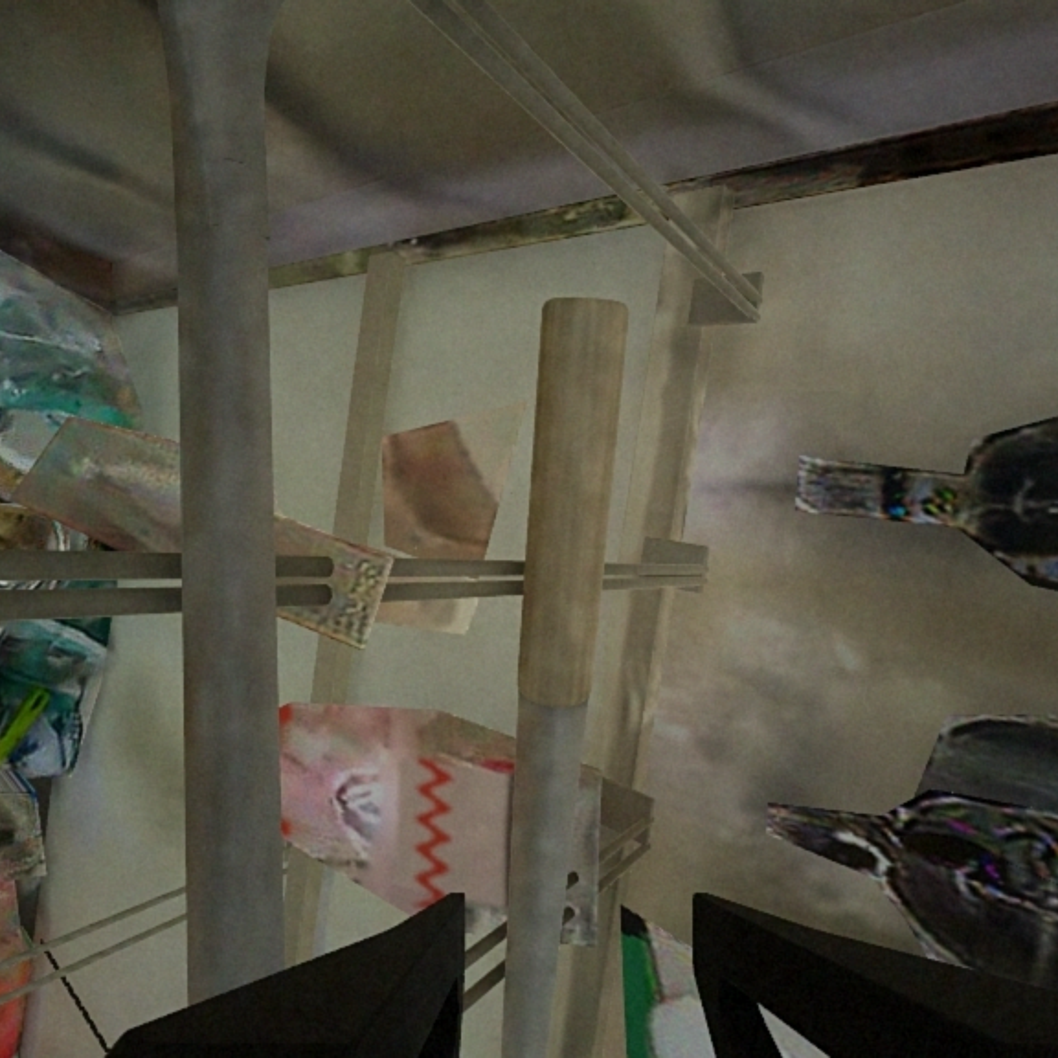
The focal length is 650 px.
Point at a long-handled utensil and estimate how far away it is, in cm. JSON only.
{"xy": [562, 450], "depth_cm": 17.2}
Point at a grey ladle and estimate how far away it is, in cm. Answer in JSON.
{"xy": [234, 375], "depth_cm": 9.7}
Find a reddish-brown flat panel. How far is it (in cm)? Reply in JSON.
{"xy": [452, 513], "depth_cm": 25.4}
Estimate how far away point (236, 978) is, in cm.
11.6
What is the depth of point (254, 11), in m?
0.094
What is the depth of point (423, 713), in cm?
31.7
